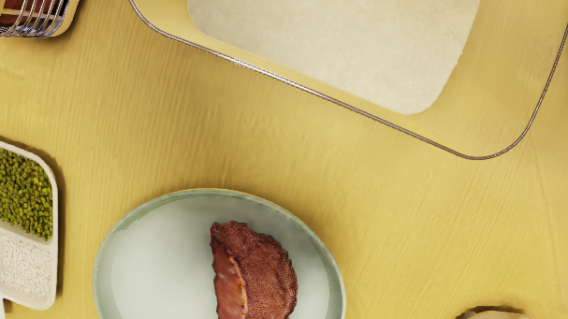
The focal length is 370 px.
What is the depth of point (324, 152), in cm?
27.1
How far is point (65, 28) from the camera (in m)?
0.213
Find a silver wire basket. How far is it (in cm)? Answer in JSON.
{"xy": [58, 25], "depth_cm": 20.2}
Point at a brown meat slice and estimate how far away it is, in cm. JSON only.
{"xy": [268, 271], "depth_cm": 28.5}
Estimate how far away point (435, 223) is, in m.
0.297
